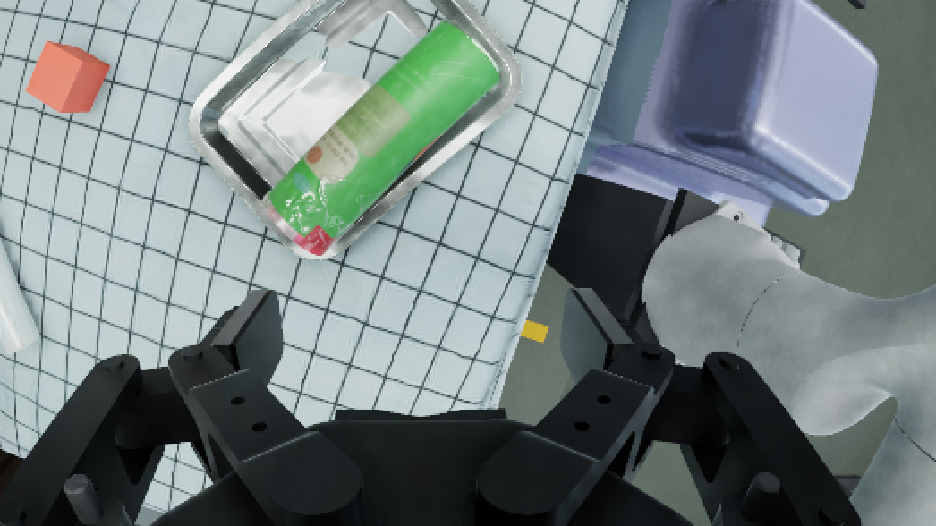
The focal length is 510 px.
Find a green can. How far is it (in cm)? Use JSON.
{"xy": [428, 74], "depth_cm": 34.4}
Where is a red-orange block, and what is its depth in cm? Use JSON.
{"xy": [68, 88], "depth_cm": 33.0}
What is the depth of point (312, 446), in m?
0.066
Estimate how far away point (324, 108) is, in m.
0.406
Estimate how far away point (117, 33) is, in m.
0.365
